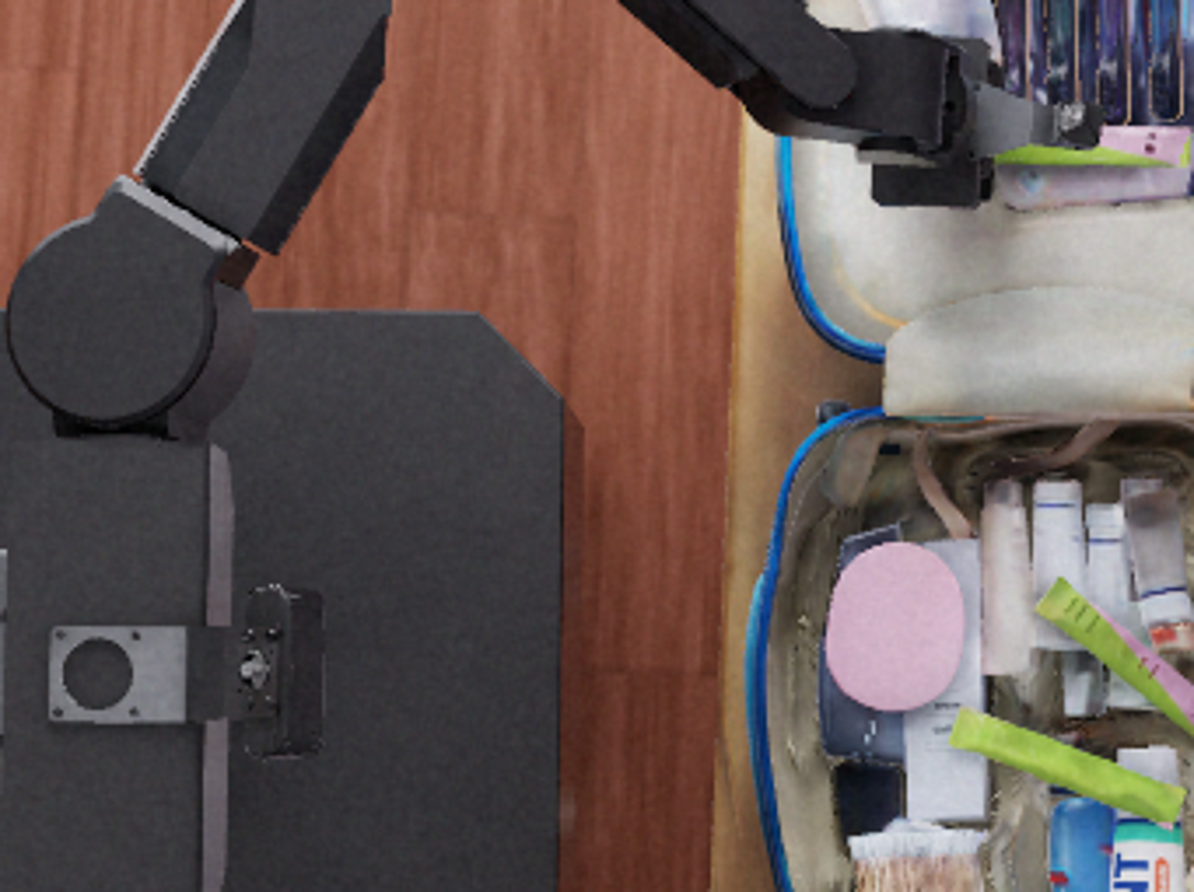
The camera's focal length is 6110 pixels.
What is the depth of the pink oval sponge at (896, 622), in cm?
362.2
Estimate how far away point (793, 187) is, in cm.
365.5
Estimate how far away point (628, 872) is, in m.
4.44
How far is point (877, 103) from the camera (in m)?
3.50
